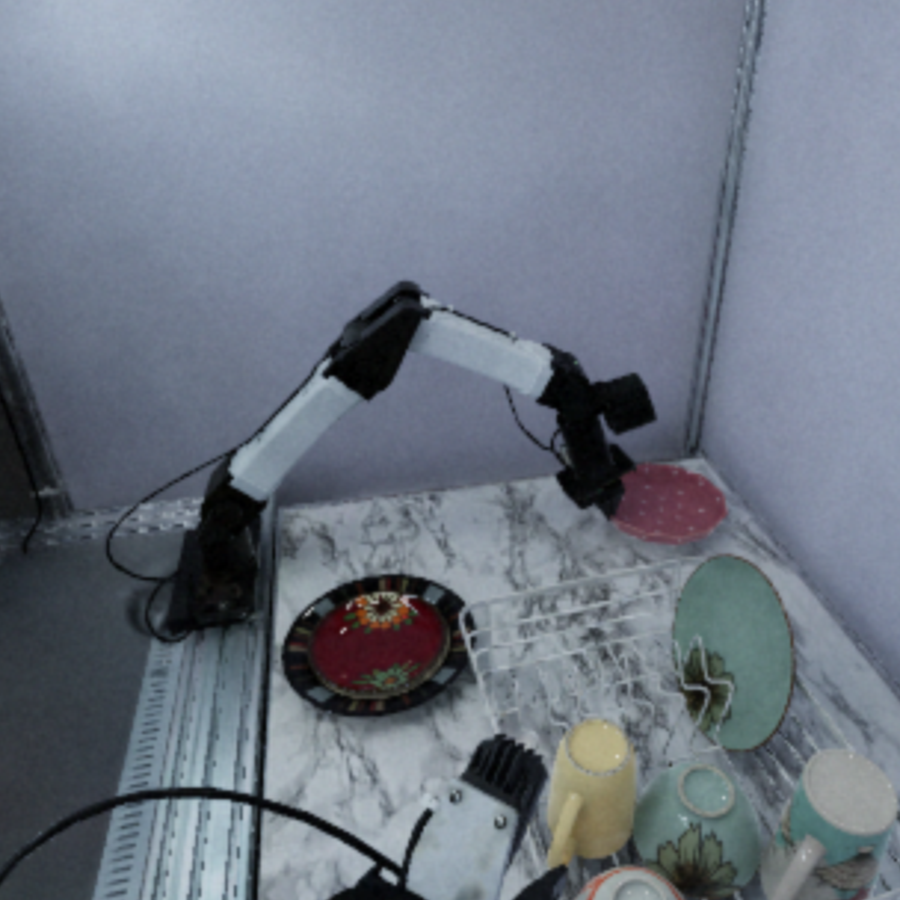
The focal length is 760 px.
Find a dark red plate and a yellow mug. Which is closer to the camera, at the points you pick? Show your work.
Dark red plate: at (386, 620), depth ≈ 94.6 cm
Yellow mug: at (593, 771), depth ≈ 64.2 cm
Compare the depths: 64.2 < 94.6
Closer: yellow mug
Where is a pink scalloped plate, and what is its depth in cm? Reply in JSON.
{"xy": [700, 504], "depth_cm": 118.4}
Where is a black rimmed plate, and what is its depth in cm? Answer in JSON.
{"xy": [368, 706], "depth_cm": 82.0}
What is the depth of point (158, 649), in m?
0.912
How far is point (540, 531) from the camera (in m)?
1.136
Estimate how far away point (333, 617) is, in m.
0.934
